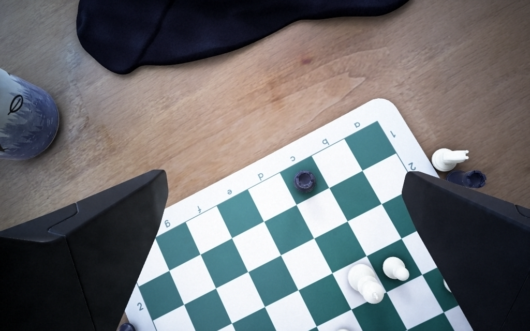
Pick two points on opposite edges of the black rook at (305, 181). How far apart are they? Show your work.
True span ≈ 2.2 cm
Edge pixels: (293, 181), (315, 181)
Span in pixels = 315 − 293 = 22 px
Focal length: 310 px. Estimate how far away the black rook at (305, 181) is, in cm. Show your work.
Distance = focal length × true span ÷ span in pixels = 310 × 2.2 ÷ 22 = 31.0 cm
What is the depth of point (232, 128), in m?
0.342
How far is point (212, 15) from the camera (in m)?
0.352
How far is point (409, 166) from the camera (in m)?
0.312
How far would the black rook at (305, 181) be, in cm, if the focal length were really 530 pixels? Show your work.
Distance = focal length × true span ÷ span in pixels = 530 × 2.2 ÷ 22 = 53.0 cm
